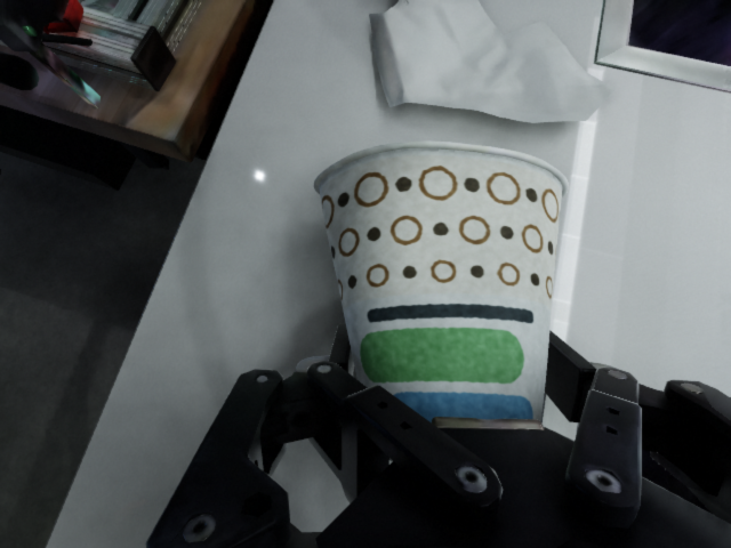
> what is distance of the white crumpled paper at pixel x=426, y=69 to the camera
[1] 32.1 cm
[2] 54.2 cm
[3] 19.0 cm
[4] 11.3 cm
[3] 19.0 cm
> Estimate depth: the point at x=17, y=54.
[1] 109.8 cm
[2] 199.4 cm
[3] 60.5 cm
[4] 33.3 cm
[4] 33.3 cm
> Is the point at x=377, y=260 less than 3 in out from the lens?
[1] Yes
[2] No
[2] No
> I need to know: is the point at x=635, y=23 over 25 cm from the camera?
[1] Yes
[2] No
[1] Yes
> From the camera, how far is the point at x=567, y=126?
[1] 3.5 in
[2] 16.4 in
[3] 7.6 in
[3] 7.6 in
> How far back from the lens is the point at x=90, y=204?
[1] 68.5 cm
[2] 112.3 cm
[2] 112.3 cm
